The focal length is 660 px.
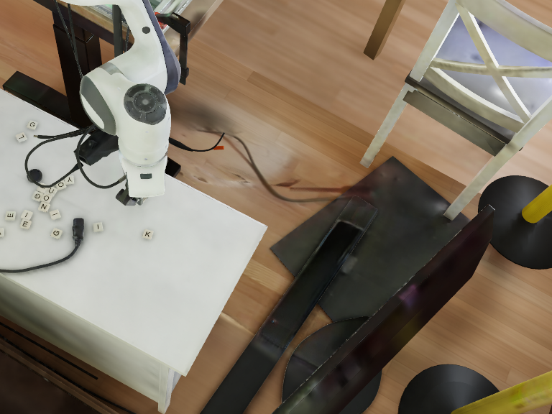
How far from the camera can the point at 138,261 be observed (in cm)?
132.5

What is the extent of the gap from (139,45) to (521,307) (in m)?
1.54

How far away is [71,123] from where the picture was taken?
6.541 feet

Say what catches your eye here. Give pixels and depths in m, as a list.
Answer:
- long black bar (284,311): 1.955 m
- television (342,374): 1.367 m
- black square board (362,279): 2.062 m
- black power cable (78,222): 1.321 m

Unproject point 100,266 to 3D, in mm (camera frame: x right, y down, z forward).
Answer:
(-352, 119, 1307)

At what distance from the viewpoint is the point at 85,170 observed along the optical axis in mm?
1395

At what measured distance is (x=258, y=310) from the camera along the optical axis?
6.453 ft

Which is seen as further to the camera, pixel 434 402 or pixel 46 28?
pixel 46 28

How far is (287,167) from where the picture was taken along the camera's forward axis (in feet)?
7.22

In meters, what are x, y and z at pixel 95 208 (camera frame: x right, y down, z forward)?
(-0.377, 0.002, 1.361)

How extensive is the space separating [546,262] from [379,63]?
91.3 centimetres

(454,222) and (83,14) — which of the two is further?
(454,222)

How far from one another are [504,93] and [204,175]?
0.95 metres

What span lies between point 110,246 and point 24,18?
1.34 meters

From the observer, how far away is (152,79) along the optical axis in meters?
1.11

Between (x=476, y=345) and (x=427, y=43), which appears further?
(x=476, y=345)

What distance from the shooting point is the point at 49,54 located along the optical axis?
2.24 metres

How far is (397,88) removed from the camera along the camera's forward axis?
2.42 meters
